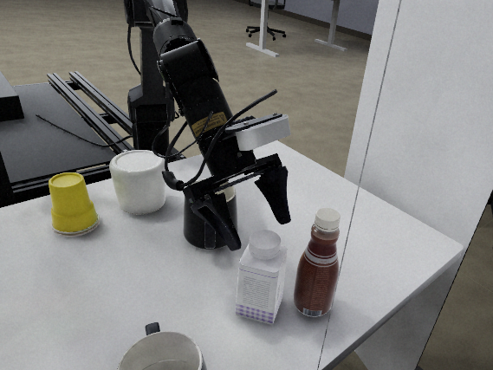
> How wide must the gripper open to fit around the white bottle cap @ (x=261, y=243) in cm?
roughly 4.0 centimetres
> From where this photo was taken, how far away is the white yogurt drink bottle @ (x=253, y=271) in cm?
Roughly 49.5 centimetres.
